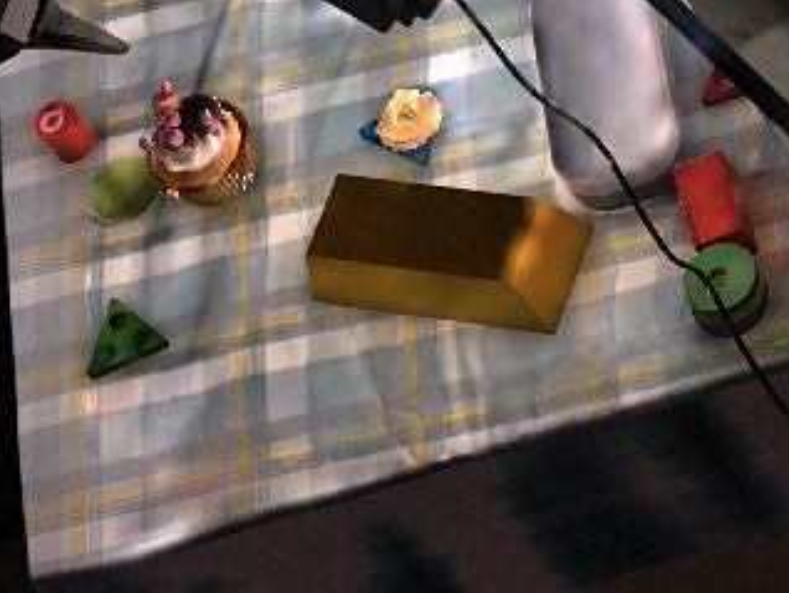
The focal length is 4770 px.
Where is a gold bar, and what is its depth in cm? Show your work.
Pixel: (519, 236)
Opposite edges: (313, 234), (577, 271)
Span in the image = sqrt((577 - 313)^2 + (271 - 234)^2) = 267 px
Actual span ≈ 16.0 cm
Distance = focal length * actual span / span in the image = 4770 * 16.0 / 267 = 285.8 cm
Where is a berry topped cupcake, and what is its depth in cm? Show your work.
Pixel: (187, 152)
Opposite edges: (182, 200), (216, 99)
Span in the image = sqrt((216 - 182)^2 + (200 - 99)^2) = 107 px
Actual span ≈ 6.5 cm
Distance = focal length * actual span / span in the image = 4770 * 6.5 / 107 = 289.8 cm
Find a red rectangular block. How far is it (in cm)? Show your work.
Pixel: (723, 194)
Opposite edges: (684, 215), (743, 200)
Span in the image = sqrt((743 - 684)^2 + (215 - 200)^2) = 61 px
Actual span ≈ 3.5 cm
Distance = focal length * actual span / span in the image = 4770 * 3.5 / 61 = 273.7 cm
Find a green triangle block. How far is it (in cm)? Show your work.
Pixel: (110, 338)
Opposite edges: (94, 379), (141, 320)
Span in the image = sqrt((141 - 94)^2 + (379 - 320)^2) = 75 px
Actual span ≈ 4.5 cm
Distance = focal length * actual span / span in the image = 4770 * 4.5 / 75 = 286.2 cm
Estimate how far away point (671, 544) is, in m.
2.844
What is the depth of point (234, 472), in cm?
280.0
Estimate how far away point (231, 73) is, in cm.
295.3
